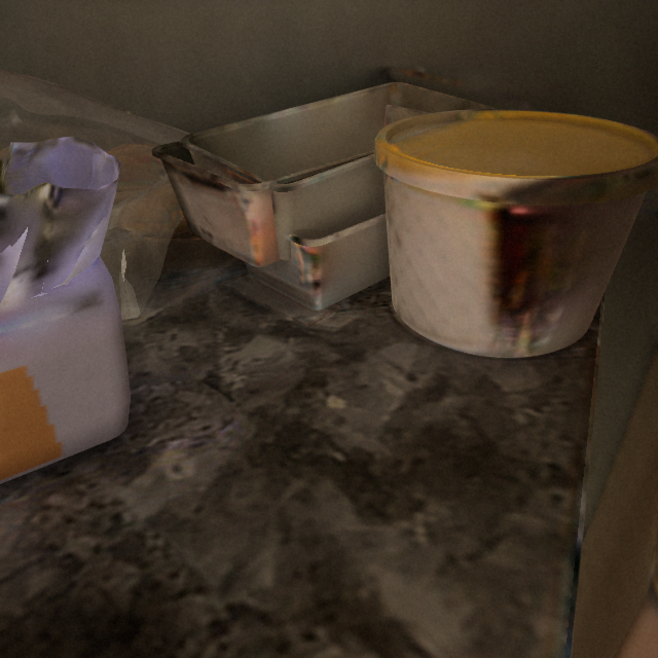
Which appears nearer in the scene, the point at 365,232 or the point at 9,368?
the point at 9,368

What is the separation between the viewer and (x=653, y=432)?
17.89 inches

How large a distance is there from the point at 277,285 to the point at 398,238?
0.129 meters

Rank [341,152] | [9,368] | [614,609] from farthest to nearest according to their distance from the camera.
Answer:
[341,152] → [614,609] → [9,368]

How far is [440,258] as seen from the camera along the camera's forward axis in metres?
0.363

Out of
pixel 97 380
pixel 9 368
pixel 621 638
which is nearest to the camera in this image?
pixel 9 368

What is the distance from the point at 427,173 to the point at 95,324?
214mm

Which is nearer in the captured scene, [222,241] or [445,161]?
[445,161]

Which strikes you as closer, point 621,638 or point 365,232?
point 621,638

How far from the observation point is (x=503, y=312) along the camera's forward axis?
0.366m

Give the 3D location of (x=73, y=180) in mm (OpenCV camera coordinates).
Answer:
(-154, -90, 325)

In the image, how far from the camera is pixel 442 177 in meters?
0.324

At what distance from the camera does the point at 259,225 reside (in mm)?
392

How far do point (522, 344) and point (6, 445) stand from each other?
328mm

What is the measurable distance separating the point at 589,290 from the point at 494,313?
0.067 m

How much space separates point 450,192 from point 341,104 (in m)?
0.266

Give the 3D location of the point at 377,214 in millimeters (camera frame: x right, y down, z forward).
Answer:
(44, -102, 481)

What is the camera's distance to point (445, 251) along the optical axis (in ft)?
1.172

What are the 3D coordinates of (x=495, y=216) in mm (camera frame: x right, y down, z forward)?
(101, -68, 327)

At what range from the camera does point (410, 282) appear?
0.399m

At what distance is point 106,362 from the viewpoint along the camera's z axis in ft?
1.013

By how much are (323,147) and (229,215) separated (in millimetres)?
184

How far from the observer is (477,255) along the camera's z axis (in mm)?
346
